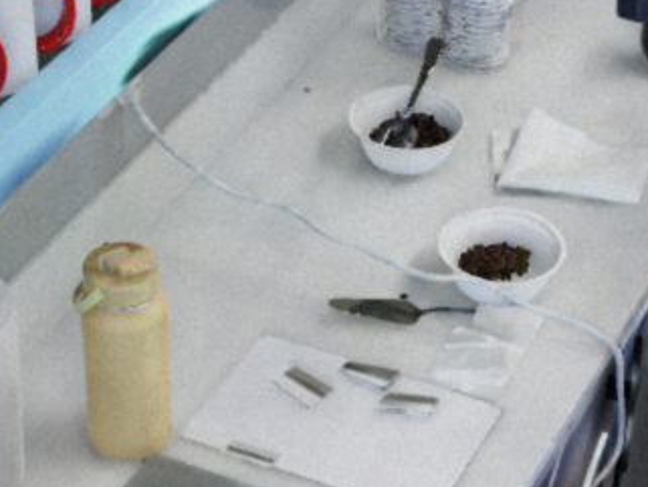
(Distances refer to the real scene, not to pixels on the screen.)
What distance separates the spot at (582, 273) from the spot at (49, 180)? No need to be exact.
0.7 m

So how far away from us is the yellow water bottle seen at (118, 425) in this picture? No need to be exact.
2.3 m

What's the distance between the yellow water bottle seen at (118, 425) and the spot at (212, 93)? No need to be exact.
0.6 m

From the camera, how far is the spot at (174, 253)? No need to be exact.
2.6 m

Estimate how far from the lens the spot at (582, 273) is. No need to be exact.
2.6 m

